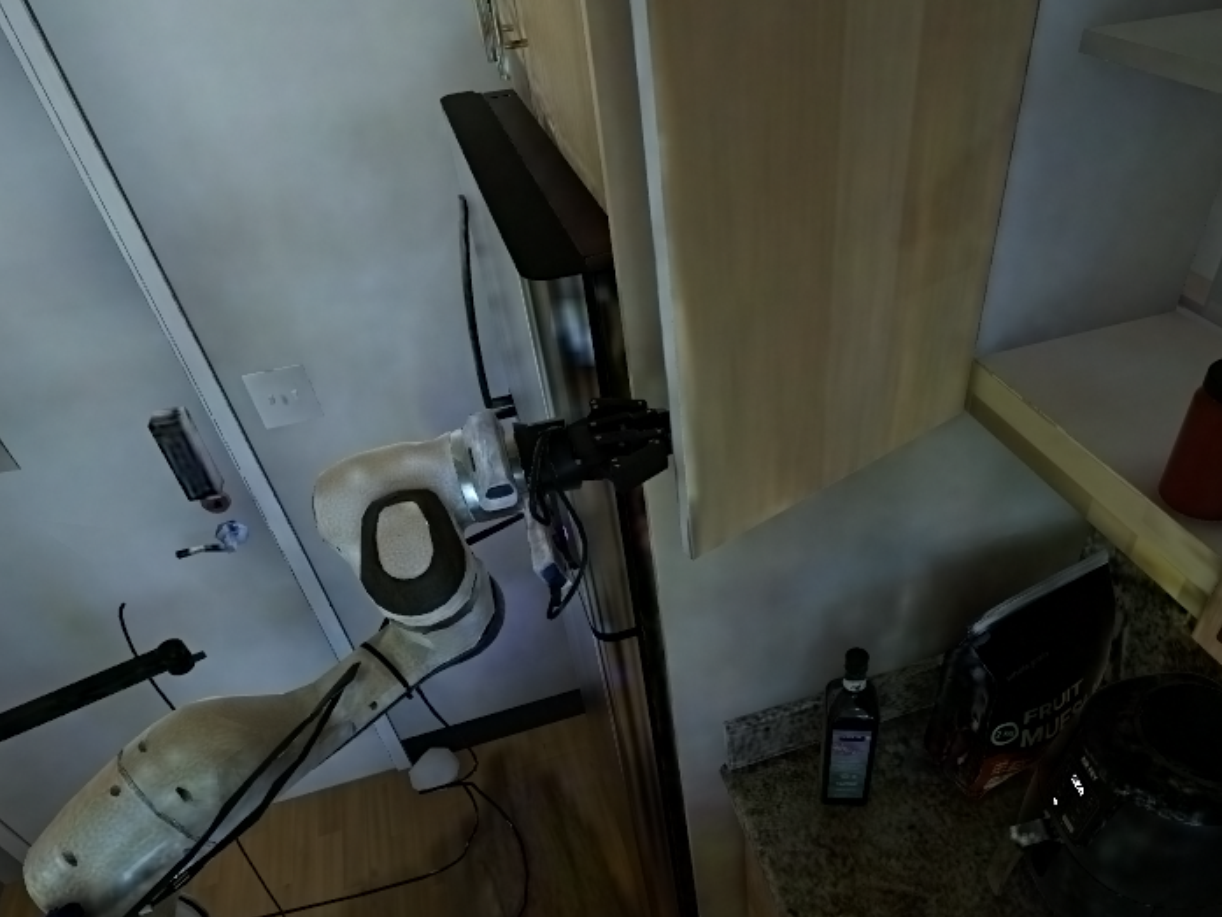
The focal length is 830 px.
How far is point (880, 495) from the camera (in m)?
1.070
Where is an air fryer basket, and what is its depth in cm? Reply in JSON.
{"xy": [1112, 916], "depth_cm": 100.7}
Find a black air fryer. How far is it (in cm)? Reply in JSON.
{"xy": [1135, 795], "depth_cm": 91.3}
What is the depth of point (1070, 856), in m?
1.024
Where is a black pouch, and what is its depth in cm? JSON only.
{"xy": [994, 705], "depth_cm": 114.8}
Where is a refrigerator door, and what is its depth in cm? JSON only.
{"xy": [565, 325], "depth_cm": 81.4}
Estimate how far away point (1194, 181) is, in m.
0.890
